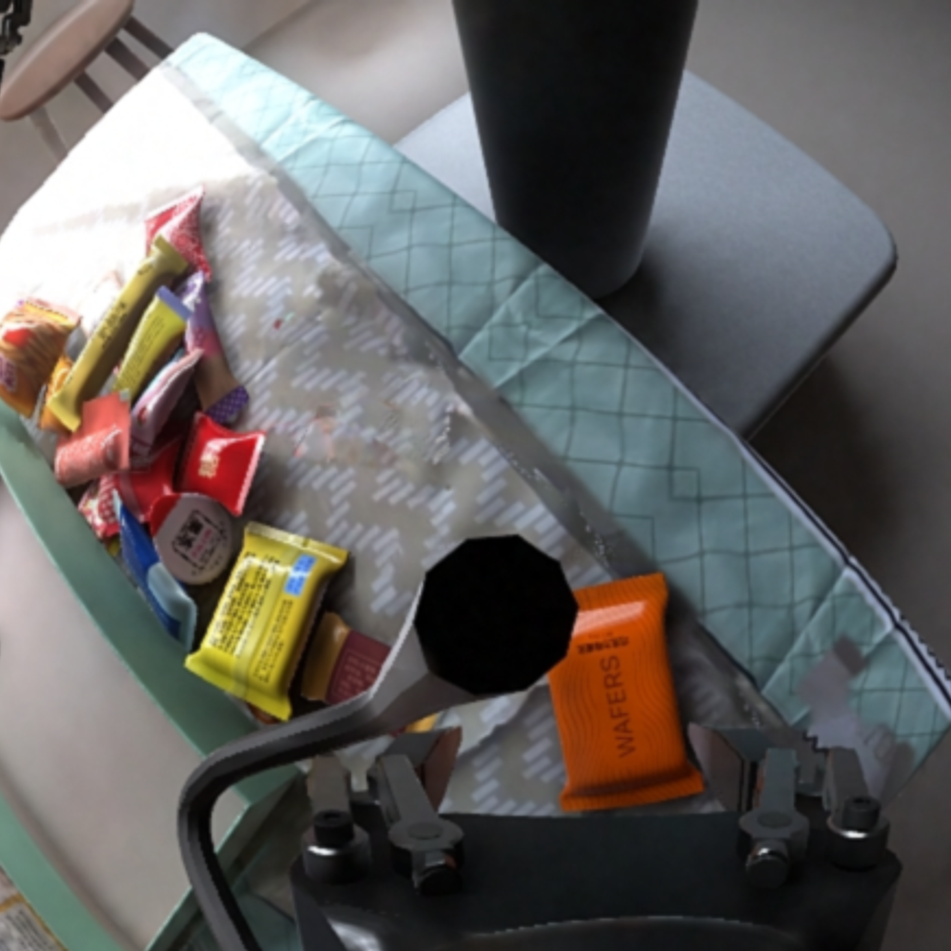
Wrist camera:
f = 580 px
Does the ray from the fingers go within 10mm of the orange biscuit packet at (620, 688)? no
Quick one: is the long salmon pink packet at (110, 432) leftward of the tool tip? yes
What is the vertical displacement of the yellow snack packet at (273, 579) from the gripper axis in the tool frame? Use mm. Tell me briefly. Around 47mm up, I think.
On the wrist camera, does the arm need to shift up or down to be pointed dead at the white lid jelly cup at (186, 518)? Tell me briefly. Move up in the image.
Before grasping the yellow snack packet at (273, 579), should you move the gripper right? no
Okay so which is closer to the fingers, the point at (727, 435) or the point at (572, 546)? Tell me briefly. The point at (572, 546) sits closer.
Seen from my wrist camera, is the long salmon pink packet at (110, 432) above or below my line, and how far? Use mm. Tell me briefly. Roughly 120mm up.
